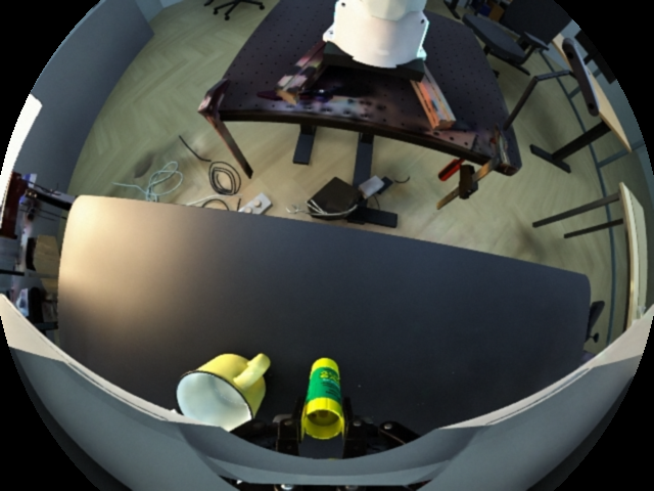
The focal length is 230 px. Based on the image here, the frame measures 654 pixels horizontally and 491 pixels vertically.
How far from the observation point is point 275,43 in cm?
34.8

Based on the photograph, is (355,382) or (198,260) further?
(198,260)

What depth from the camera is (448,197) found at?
19.27 inches

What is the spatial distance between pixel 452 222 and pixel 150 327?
1245 mm

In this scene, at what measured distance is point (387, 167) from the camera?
3.619 ft

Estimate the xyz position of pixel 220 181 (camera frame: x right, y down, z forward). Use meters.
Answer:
(-0.555, -0.332, 1.078)

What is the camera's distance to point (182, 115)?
1.150 meters

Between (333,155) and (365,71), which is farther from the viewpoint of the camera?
(333,155)

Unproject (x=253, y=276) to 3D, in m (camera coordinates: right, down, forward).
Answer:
(-0.095, 0.041, 0.288)

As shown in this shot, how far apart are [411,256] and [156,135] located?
5.534 ft

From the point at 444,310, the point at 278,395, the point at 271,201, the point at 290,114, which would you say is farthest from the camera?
the point at 271,201

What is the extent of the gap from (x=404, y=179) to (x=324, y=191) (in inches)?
17.41

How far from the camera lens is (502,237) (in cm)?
106.3

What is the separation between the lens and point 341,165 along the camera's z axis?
43.27 inches

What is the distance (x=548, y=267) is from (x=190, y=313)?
2.043 ft

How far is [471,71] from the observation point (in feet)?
1.158

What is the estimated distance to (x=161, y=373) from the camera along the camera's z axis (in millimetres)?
261
